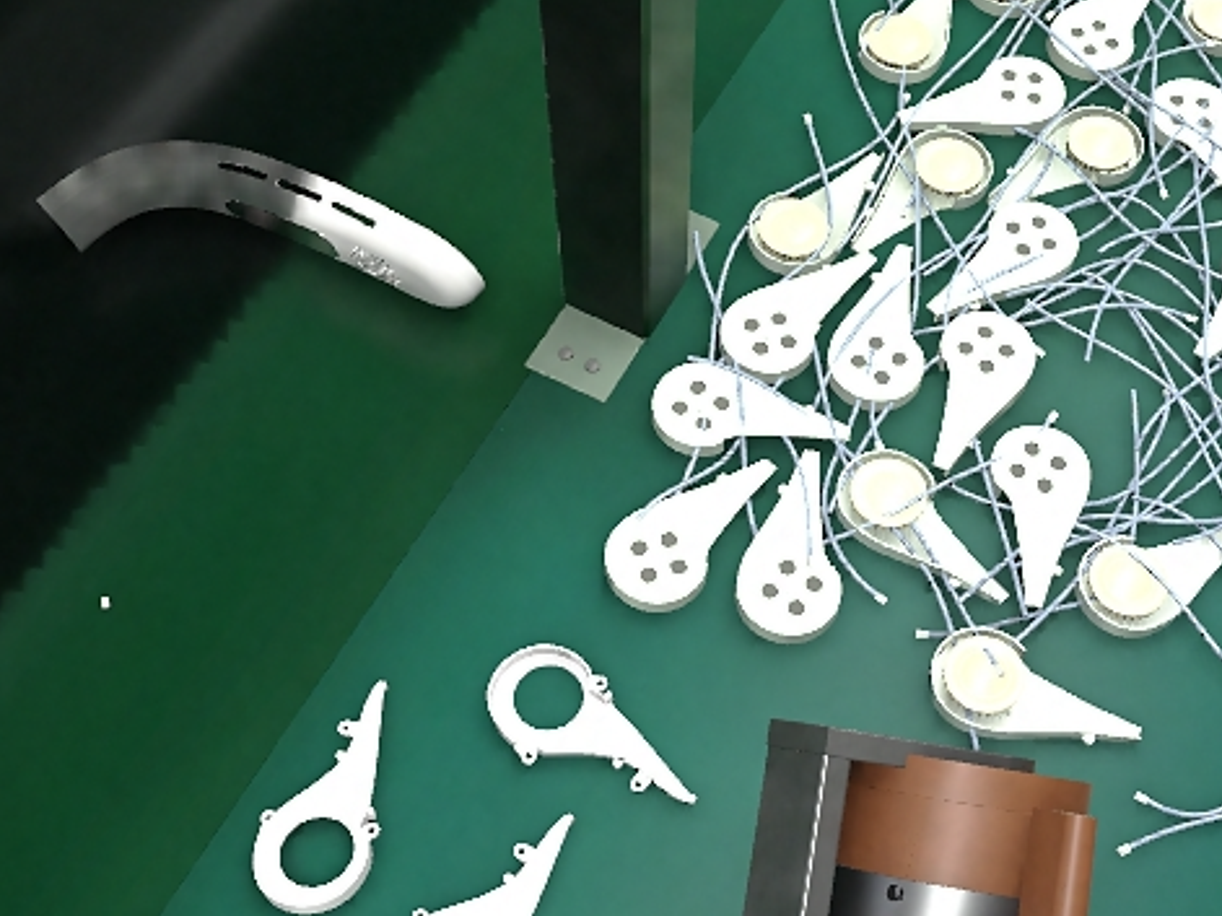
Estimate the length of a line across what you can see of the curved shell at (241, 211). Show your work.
Physical size ≈ 18.6 cm
Edges: (57, 183), (445, 242)
Size in the image = √((445 - 57)² + (242 - 183)²) = 392 px
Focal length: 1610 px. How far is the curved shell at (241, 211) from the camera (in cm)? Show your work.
Depth = focal length × physical size / size in the image = 1610 × 18.6 / 392 = 76.4 cm
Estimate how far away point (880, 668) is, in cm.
67.6
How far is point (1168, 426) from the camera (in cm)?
74.0
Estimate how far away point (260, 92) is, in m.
0.835
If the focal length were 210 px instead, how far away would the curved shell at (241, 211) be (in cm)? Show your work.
Depth = focal length × physical size / size in the image = 210 × 18.6 / 392 = 10.0 cm
